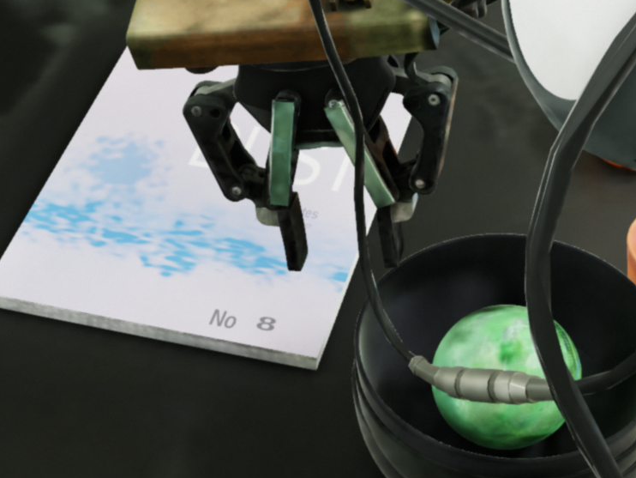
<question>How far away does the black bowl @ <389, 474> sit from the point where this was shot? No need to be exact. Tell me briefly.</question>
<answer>The depth is 1.05 metres.</answer>
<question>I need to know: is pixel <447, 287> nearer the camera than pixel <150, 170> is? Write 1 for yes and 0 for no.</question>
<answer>1</answer>
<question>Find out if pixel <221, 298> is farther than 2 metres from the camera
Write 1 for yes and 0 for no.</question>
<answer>0</answer>
